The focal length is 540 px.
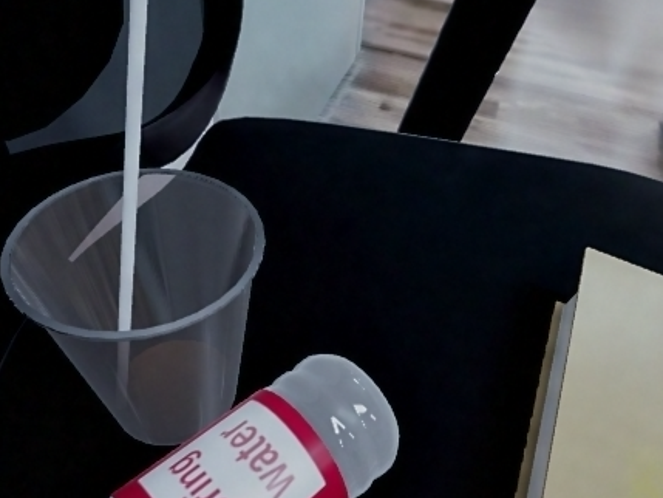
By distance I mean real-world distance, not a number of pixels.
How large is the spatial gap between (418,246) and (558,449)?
18.3 centimetres

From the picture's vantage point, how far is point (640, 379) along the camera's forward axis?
252 millimetres

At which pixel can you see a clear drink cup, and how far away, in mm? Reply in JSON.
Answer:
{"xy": [178, 313], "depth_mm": 292}

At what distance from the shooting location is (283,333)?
318 mm

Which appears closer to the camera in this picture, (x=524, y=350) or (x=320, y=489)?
(x=320, y=489)

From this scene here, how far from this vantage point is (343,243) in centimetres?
37.8

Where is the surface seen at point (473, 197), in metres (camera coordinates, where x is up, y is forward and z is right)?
(0.041, 0.427, 0.113)

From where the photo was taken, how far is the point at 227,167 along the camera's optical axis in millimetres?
432

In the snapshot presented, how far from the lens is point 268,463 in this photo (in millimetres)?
197

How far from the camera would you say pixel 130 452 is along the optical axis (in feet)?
0.85

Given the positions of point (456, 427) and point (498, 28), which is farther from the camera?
point (498, 28)

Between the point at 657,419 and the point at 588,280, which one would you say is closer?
the point at 657,419

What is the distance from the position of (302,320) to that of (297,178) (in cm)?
14.2

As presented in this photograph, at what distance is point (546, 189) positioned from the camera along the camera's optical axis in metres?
0.44

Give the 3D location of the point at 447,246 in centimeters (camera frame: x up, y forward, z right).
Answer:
(0.1, 38.3, 8.2)

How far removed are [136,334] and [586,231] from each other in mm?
345

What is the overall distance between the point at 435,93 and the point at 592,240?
0.18 meters

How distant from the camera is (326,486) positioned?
204mm
